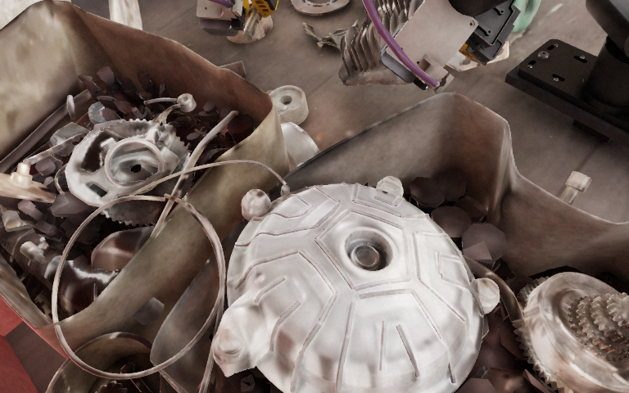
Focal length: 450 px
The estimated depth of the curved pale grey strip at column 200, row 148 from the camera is 37.6 cm.
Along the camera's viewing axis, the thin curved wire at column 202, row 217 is 32.6 cm out.
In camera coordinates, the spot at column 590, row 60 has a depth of 50.8 cm.
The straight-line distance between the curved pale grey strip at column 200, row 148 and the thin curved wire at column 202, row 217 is 7.6 cm.
